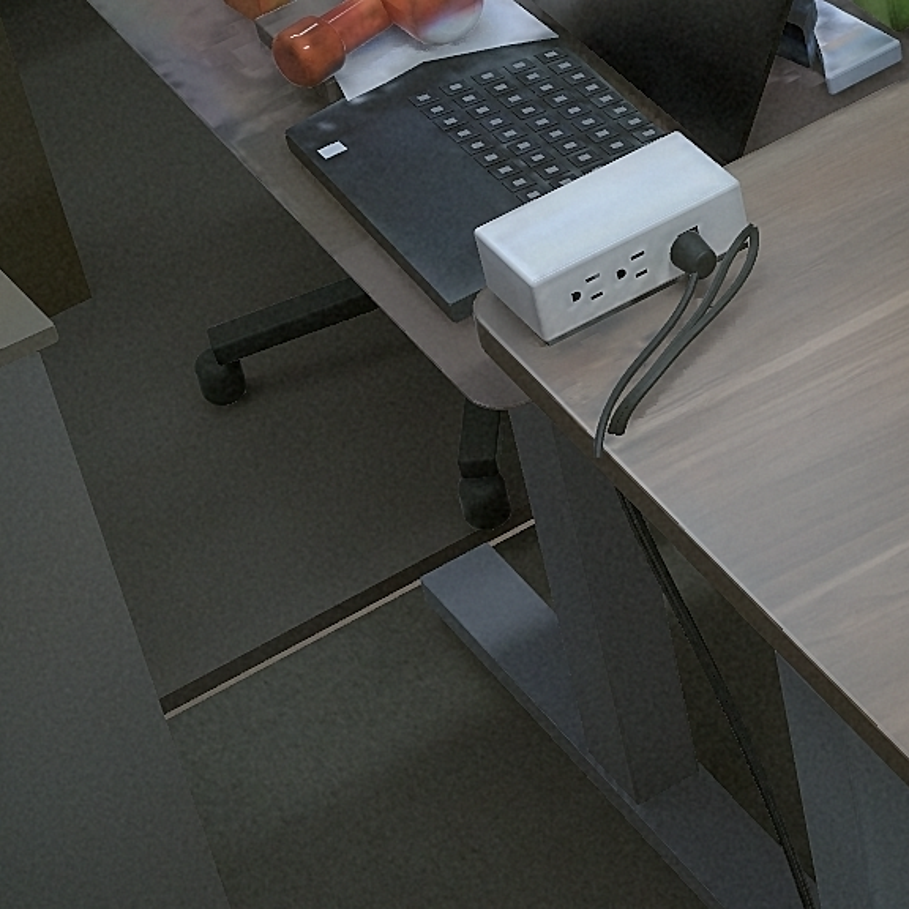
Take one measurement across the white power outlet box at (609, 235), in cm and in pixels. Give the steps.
Actual size: about 15.1 cm
Opposite edges: (495, 293), (731, 175)
Size in pixels = sqrt((731 - 495)^2 + (293 - 175)^2) = 264 px
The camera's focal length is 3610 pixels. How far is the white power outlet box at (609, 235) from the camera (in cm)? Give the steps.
Depth = focal length * actual size / size in pixels = 3610 * 15.1 / 264 = 206.5 cm
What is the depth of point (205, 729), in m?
3.135
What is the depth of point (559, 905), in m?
2.931
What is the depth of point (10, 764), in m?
2.746
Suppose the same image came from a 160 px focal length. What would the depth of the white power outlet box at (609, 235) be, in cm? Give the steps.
Depth = focal length * actual size / size in pixels = 160 * 15.1 / 264 = 9.2 cm
